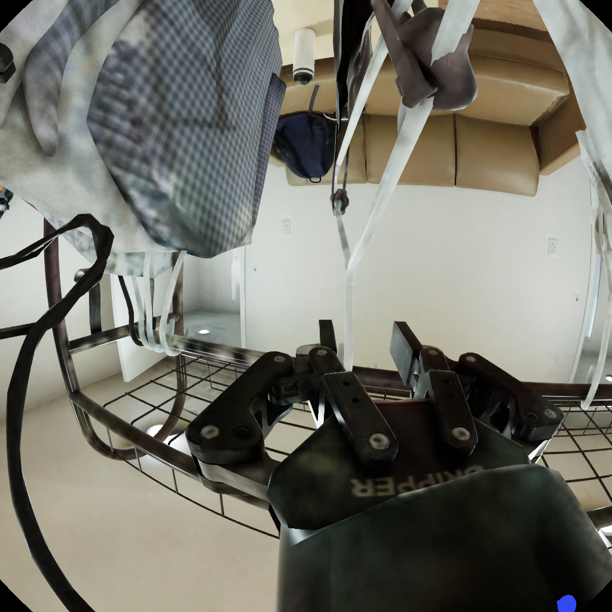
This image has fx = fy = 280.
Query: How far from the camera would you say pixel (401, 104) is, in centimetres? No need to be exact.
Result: Approximately 8 cm.
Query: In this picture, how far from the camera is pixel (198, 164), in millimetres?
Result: Approximately 295 mm.
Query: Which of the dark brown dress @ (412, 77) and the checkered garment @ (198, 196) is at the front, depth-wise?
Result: The dark brown dress.
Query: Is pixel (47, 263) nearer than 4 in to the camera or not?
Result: Nope.
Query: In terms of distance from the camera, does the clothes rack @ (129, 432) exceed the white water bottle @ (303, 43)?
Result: Nope.
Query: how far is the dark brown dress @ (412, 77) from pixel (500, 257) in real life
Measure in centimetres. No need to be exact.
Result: Approximately 204 cm.
